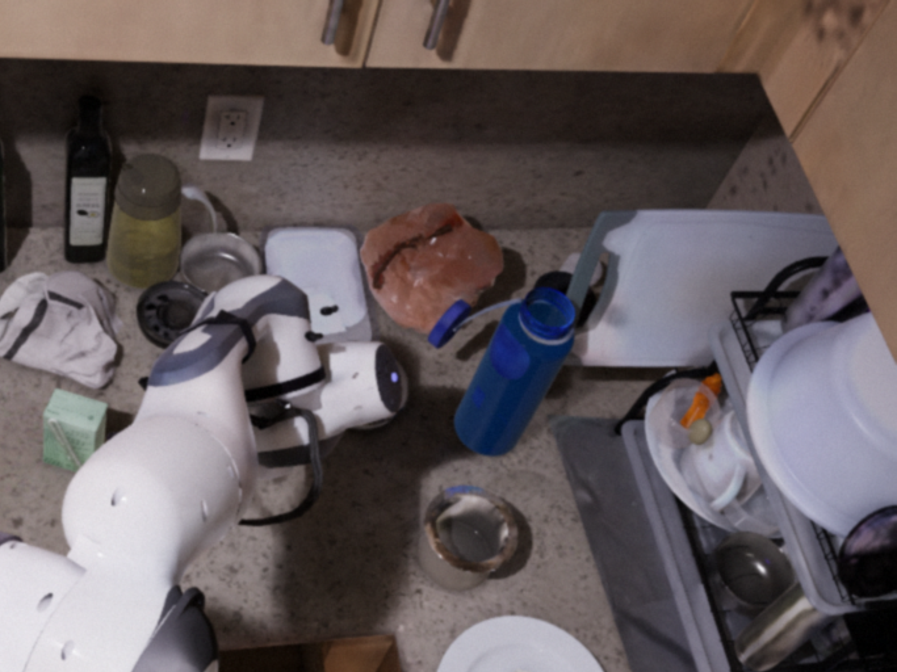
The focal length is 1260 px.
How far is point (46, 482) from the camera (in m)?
1.502
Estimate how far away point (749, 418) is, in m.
1.359
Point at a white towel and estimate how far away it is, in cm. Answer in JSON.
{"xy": [67, 328], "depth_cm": 156.8}
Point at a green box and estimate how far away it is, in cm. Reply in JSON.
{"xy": [63, 448], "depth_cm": 147.4}
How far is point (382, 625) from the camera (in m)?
1.500
